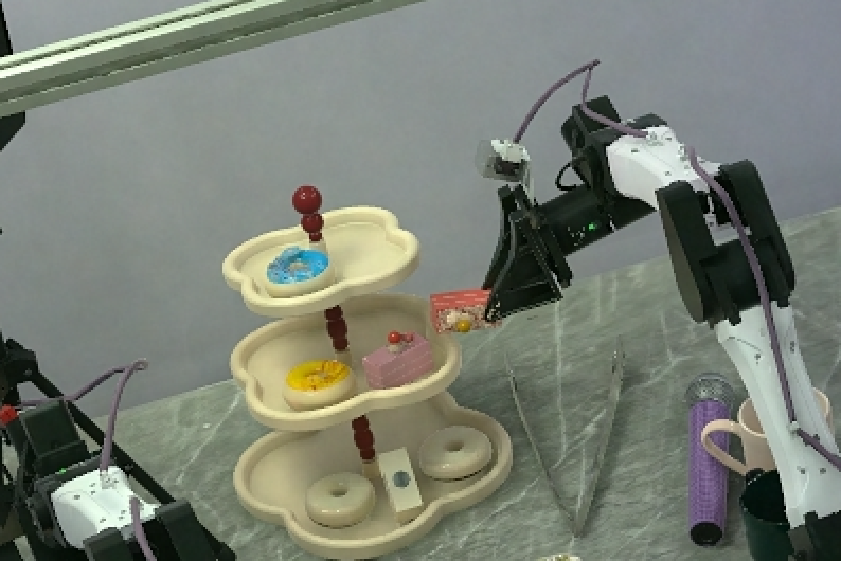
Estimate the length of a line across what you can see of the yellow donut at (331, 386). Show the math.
Actual size ~ 7.4 cm
Edges: (281, 393), (355, 375)
Size in pixels = sqrt((355 - 281)**2 + (393 - 375)**2) = 76 px
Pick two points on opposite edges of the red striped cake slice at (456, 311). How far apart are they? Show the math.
Actual size ~ 5.4 cm
Edges: (430, 315), (484, 308)
Size in pixels = sqrt((484 - 430)**2 + (315 - 308)**2) = 54 px
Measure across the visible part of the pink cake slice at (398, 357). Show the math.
Actual size ~ 7.1 cm
Edges: (366, 375), (429, 341)
Size in pixels = sqrt((429 - 366)**2 + (375 - 341)**2) = 72 px
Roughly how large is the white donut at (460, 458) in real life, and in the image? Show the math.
Actual size ~ 7.2 cm
Edges: (419, 454), (491, 454)
Size in pixels = 491 - 419 = 72 px
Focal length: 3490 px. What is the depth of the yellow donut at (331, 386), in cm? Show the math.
Depth = focal length * actual size / size in pixels = 3490 * 7.4 / 76 = 339.8 cm
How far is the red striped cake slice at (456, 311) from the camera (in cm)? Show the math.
Depth = focal length * actual size / size in pixels = 3490 * 5.4 / 54 = 349.0 cm
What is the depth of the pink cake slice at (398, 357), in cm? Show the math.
Depth = focal length * actual size / size in pixels = 3490 * 7.1 / 72 = 344.2 cm
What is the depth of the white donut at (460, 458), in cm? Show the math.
Depth = focal length * actual size / size in pixels = 3490 * 7.2 / 72 = 349.0 cm
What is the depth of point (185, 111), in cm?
364.5
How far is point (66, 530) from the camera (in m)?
2.982
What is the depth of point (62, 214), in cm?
367.3
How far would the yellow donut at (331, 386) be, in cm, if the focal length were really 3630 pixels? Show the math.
Depth = focal length * actual size / size in pixels = 3630 * 7.4 / 76 = 353.4 cm
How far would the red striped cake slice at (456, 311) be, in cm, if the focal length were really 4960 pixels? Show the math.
Depth = focal length * actual size / size in pixels = 4960 * 5.4 / 54 = 496.0 cm
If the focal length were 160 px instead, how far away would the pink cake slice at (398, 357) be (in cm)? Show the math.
Depth = focal length * actual size / size in pixels = 160 * 7.1 / 72 = 15.8 cm
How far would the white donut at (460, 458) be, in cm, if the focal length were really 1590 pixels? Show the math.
Depth = focal length * actual size / size in pixels = 1590 * 7.2 / 72 = 159.0 cm
